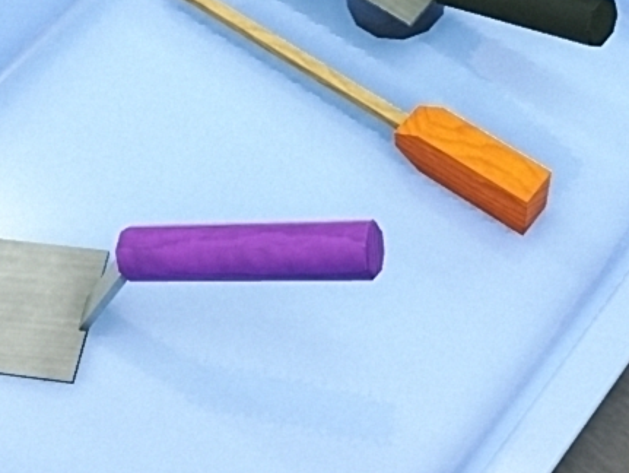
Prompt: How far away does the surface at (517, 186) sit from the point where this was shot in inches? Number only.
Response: 14.2

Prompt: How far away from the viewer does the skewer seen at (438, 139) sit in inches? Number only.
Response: 14.6

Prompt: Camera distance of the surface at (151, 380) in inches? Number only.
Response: 14.4

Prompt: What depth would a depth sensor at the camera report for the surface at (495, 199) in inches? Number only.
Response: 14.5

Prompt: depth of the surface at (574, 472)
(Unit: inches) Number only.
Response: 13.5

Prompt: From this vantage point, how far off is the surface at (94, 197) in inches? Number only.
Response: 15.7

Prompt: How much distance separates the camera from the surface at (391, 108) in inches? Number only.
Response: 15.3

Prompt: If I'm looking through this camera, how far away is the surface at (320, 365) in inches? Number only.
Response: 14.3

